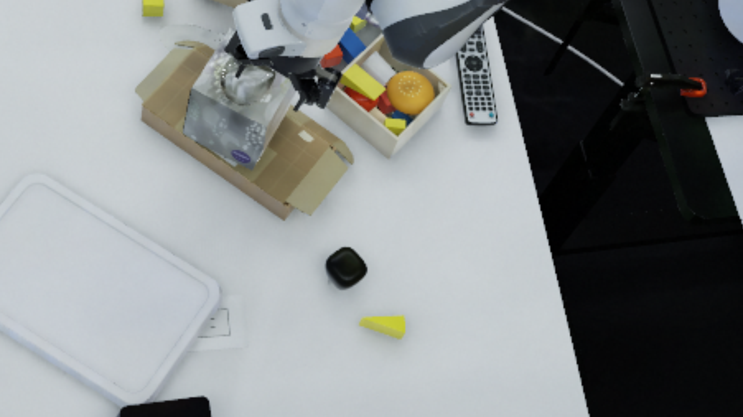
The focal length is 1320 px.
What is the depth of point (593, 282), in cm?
276.5
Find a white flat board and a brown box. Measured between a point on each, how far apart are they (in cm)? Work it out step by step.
White flat board: pixel (124, 318), depth ≈ 171.1 cm
Brown box: pixel (307, 165), depth ≈ 184.7 cm
Gap across the image ≈ 29.7 cm
Depth gap = 184.7 - 171.1 = 13.6 cm
Straight-line distance = √(gap across the image² + depth gap²) = √(29.7² + 13.6²) = 32.7 cm
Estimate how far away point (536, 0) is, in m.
3.096
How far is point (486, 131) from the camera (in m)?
2.001
